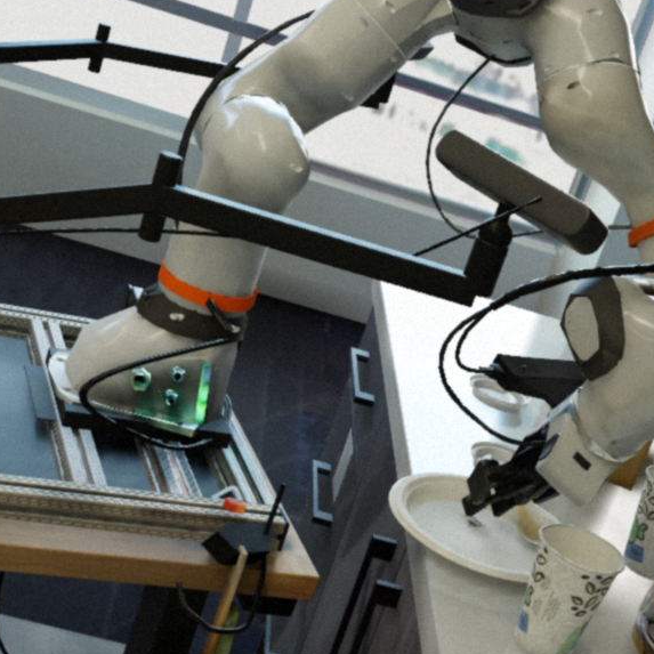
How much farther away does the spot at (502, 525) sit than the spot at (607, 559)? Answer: Around 0.24 metres.
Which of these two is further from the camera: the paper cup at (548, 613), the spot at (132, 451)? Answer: The spot at (132, 451).
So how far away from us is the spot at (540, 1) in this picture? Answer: Around 1.43 metres.
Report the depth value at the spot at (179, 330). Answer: Around 1.60 metres.
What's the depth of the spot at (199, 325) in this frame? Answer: Around 1.60 metres.
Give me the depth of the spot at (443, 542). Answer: Around 1.50 metres.
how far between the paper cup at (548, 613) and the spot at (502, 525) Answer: Around 0.27 metres.
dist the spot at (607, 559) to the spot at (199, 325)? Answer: Around 0.55 metres.
